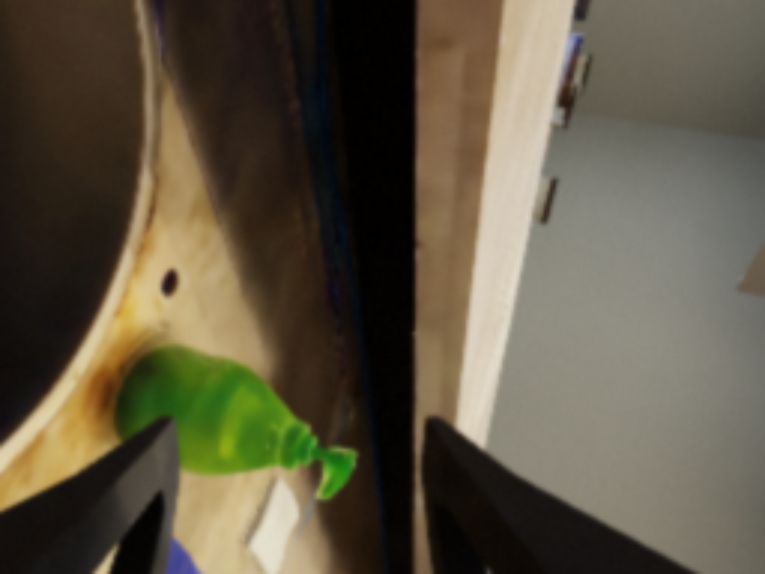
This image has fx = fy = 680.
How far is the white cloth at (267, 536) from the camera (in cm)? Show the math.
Actual size ≈ 10.4 cm
Edge pixels: (257, 565), (286, 486)
Apparent size = √((286 − 257)² + (565 − 486)²) = 84 px
Distance from the camera = focal length × actual size ÷ apparent size = 680 × 10.4 ÷ 84 = 84.2 cm
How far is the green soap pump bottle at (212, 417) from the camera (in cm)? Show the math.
Actual size ≈ 11.9 cm
Edge pixels: (122, 381), (282, 445)
Apparent size = √((282 − 122)² + (445 − 381)²) = 172 px
Distance from the camera = focal length × actual size ÷ apparent size = 680 × 11.9 ÷ 172 = 47.0 cm
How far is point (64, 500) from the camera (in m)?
0.09
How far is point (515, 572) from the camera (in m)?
0.08
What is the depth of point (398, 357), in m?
1.15
